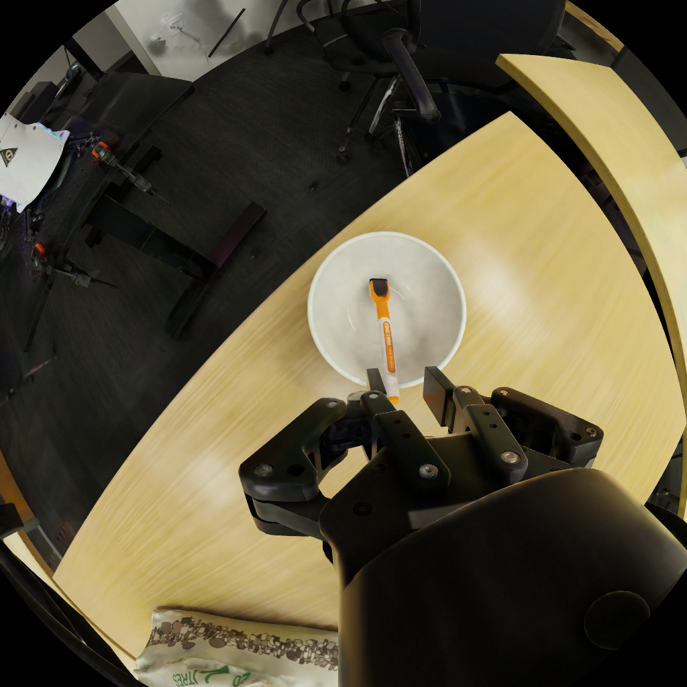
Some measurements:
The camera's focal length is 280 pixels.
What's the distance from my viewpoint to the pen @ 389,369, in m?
0.210 meters
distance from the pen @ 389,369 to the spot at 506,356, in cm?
16.2 centimeters
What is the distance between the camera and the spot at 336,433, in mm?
116 millimeters
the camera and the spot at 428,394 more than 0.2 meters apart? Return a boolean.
False
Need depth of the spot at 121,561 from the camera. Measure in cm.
27.6 centimeters
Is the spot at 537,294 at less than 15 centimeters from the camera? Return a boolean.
False
